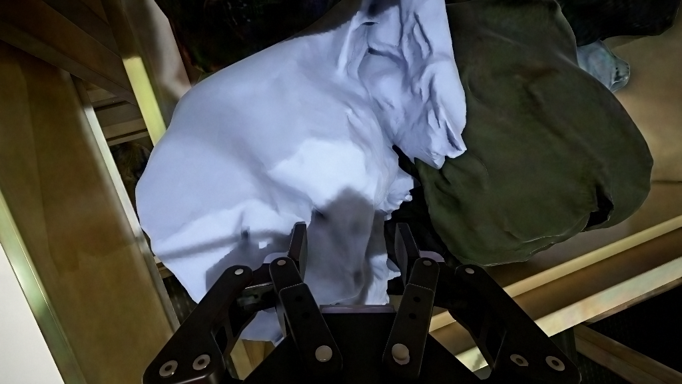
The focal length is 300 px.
Query: To aim at the spot at (x=366, y=78), where should the TCP go, across and up or down?
Result: Correction is 0.7 in to the right and 3.3 in up.
Query: Estimate how much forward motion is left before the fingertips come level with the spot at (x=366, y=78).
Result: Roughly 5.4 in.
Query: Does the end effector have to travel left to line up with the spot at (x=537, y=245)? (Y/N)
Result: N
Query: how should the end effector move to reach the spot at (x=623, y=77), relative to itself
Result: About 13.9 in to the right, 3.2 in up and 9.4 in forward.
